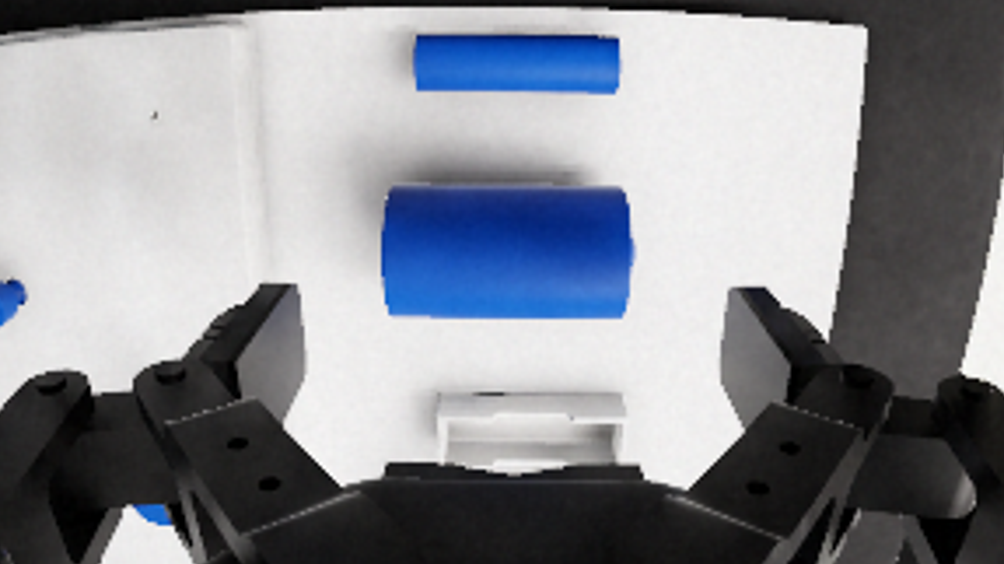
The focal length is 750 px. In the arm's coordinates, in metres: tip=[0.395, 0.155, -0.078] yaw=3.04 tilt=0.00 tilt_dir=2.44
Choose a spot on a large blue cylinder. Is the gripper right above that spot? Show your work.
Large blue cylinder: pixel (575, 278)
Spot straight below the gripper: (513, 283)
Offset right in the picture ≈ 0.014 m
Offset up in the picture ≈ 0.001 m
Picture right, in the arm's axes = (cos(yaw), sin(yaw)) = (cos(3.04), sin(3.04)) = (-0.995, 0.101)
Picture up, in the arm's axes = (-sin(yaw), cos(yaw)) = (-0.101, -0.995)
Move = offset right × picture right + offset up × picture up = 0.014 × (-0.995, 0.101) + 0.001 × (-0.101, -0.995) = (-0.014, 0.000) m
Goal = tip + move = (0.395, 0.155) + (-0.014, 0.000) = (0.381, 0.155) m
Length of the move = √((-0.014)² + 0.000²) = 0.014 m
Lined up (within 0.02 m)? 0.014 < 0.02, so yes
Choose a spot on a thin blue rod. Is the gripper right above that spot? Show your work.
Thin blue rod: pixel (512, 54)
Spot straight below the gripper: (513, 283)
Offset right in the picture ≈ -0.001 m
Offset up in the picture ≈ 0.050 m
Picture right, in the arm's axes = (cos(yaw), sin(yaw)) = (cos(3.04), sin(3.04)) = (-0.995, 0.101)
Picture up, in the arm's axes = (-sin(yaw), cos(yaw)) = (-0.101, -0.995)
Move = offset right × picture right + offset up × picture up = -0.001 × (-0.995, 0.101) + 0.050 × (-0.101, -0.995) = (-0.004, -0.050) m
Goal = tip + move = (0.395, 0.155) + (-0.004, -0.050) = (0.391, 0.105) m
Length of the move = √((-0.004)² + (-0.050)²) = 0.050 m
Lined up (within 0.02 m)? 0.050 ≥ 0.02, so no
